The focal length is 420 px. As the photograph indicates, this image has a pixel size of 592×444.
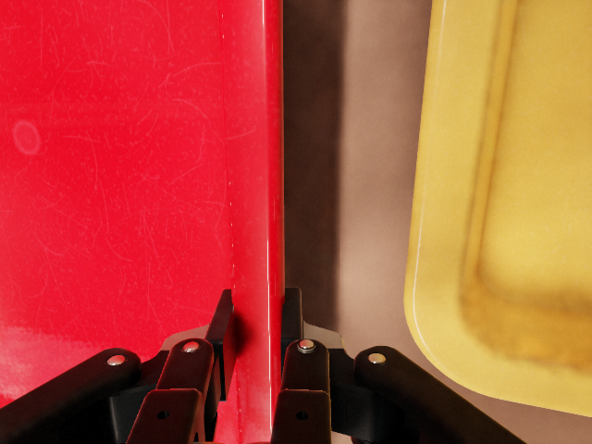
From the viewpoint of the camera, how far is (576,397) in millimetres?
138

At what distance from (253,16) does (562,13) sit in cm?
9.7

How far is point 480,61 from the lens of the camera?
4.64 inches

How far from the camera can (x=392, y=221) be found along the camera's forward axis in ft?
0.562

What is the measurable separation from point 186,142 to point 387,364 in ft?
0.362

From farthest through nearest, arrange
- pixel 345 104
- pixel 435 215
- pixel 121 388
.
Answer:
1. pixel 345 104
2. pixel 435 215
3. pixel 121 388

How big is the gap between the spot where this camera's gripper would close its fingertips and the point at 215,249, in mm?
33

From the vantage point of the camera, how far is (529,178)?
14.9 cm

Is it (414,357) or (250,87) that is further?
(414,357)

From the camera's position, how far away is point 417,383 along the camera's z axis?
3.95 inches

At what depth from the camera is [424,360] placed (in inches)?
7.31

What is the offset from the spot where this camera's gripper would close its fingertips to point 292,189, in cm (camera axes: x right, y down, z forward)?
(1.1, -4.9, 1.8)

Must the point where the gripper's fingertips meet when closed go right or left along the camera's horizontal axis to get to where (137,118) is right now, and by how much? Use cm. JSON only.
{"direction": "left", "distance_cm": 5.0}

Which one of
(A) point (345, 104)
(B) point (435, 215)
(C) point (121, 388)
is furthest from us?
(A) point (345, 104)

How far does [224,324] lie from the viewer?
0.132m

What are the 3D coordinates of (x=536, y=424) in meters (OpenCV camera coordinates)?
(0.102, 0.086, 0.179)

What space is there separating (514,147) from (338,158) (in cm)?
6.4

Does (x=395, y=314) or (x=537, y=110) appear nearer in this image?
(x=537, y=110)

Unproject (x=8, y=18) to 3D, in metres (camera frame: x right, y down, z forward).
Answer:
(-0.118, -0.083, 0.173)

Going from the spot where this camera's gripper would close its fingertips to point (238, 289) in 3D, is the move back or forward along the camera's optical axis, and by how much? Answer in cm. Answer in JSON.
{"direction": "back", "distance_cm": 2.0}

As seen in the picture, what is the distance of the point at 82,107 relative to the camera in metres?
0.174

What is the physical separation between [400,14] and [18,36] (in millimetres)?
153

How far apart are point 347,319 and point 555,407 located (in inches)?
3.26

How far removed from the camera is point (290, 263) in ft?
0.626

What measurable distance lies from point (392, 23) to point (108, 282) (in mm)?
164

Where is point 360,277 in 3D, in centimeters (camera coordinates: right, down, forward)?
(2.8, 2.4, 18.3)
